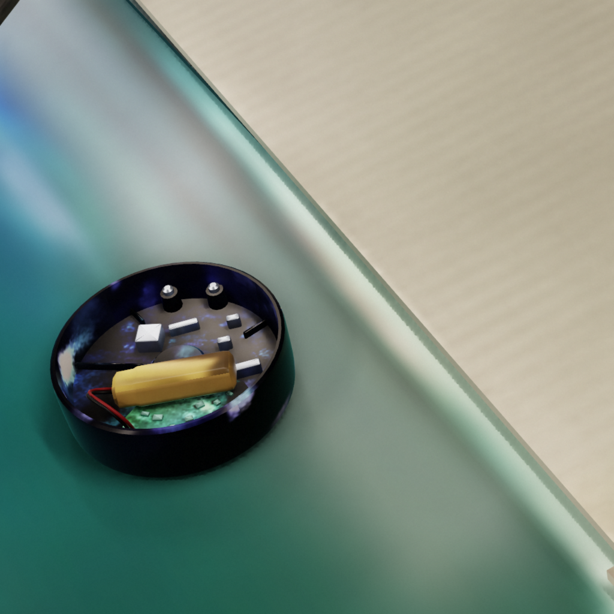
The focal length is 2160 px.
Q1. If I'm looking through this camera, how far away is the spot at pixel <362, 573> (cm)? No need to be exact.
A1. Its depth is about 47 centimeters.

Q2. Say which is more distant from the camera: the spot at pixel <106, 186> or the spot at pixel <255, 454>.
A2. the spot at pixel <106, 186>

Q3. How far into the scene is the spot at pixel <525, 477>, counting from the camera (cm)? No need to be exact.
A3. It's about 48 centimeters away.

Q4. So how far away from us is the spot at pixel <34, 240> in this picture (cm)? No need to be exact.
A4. 57 centimeters from the camera.

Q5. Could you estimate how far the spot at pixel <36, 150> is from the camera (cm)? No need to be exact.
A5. About 60 centimeters from the camera.

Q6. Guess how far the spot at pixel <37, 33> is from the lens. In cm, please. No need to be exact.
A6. Approximately 64 centimeters.

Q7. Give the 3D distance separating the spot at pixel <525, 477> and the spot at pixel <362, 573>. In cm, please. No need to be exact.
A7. My estimate is 4 centimeters.

